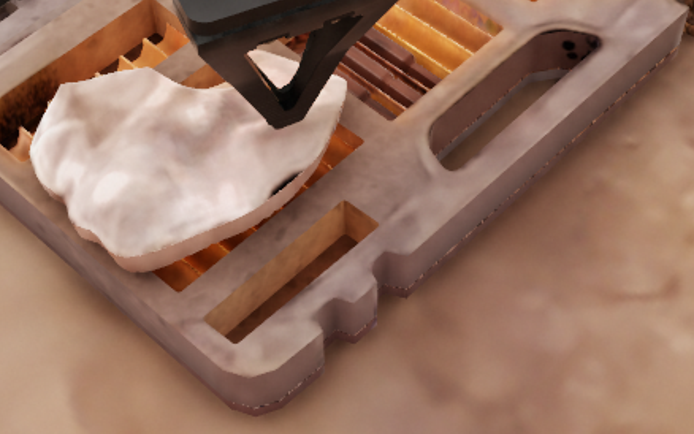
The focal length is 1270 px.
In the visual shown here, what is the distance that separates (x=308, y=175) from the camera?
0.48 m

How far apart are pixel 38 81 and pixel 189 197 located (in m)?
0.11

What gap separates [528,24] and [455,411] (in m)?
0.17

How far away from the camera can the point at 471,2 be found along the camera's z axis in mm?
546

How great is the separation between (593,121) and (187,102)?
17.3 centimetres

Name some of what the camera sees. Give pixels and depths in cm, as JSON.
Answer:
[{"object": "crumpled white cloth", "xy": [152, 203], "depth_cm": 45.4}]

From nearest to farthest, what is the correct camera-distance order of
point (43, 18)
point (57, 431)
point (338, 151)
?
1. point (57, 431)
2. point (338, 151)
3. point (43, 18)

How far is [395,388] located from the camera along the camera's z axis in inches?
18.36

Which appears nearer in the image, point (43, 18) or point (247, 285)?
point (247, 285)

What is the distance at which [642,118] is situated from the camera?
0.54m

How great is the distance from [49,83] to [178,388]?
15.0 cm

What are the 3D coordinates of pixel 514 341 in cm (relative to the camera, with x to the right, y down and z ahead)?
(6.3, 4.7, 47.8)

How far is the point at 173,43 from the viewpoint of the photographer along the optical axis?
553 mm

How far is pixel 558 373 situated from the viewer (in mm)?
469

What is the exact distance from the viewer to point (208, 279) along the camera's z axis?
46.2cm

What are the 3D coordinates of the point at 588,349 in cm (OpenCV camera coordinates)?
(9.0, 4.9, 47.5)

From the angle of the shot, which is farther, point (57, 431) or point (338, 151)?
point (338, 151)

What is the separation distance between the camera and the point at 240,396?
45.1cm
